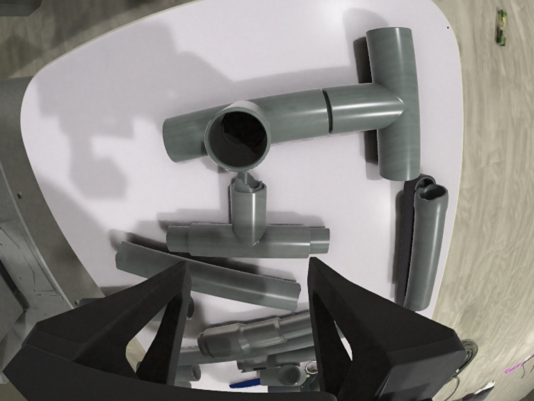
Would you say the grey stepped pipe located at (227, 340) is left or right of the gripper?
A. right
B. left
B. left
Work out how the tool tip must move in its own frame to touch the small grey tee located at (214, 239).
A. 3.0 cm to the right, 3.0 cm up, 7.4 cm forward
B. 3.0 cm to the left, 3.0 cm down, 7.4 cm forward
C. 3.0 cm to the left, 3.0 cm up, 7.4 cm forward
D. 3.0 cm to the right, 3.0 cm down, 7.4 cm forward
B. 3.0 cm to the left, 3.0 cm down, 7.4 cm forward
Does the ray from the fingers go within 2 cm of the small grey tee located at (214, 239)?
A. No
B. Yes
A. No
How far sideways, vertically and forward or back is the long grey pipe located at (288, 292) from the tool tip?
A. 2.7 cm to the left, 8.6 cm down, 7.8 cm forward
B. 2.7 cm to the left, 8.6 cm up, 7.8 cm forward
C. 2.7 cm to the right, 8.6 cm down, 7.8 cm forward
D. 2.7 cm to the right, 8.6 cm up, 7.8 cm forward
C. 2.7 cm to the right, 8.6 cm down, 7.8 cm forward
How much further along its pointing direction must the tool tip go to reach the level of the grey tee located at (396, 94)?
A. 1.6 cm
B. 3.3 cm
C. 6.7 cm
C. 6.7 cm
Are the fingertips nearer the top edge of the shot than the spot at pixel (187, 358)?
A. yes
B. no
A. yes
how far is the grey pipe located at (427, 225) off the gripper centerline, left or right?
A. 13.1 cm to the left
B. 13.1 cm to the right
B. 13.1 cm to the right
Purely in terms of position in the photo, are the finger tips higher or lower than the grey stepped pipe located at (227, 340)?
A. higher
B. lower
A. higher
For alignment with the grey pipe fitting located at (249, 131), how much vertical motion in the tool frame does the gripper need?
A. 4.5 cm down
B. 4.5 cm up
B. 4.5 cm up
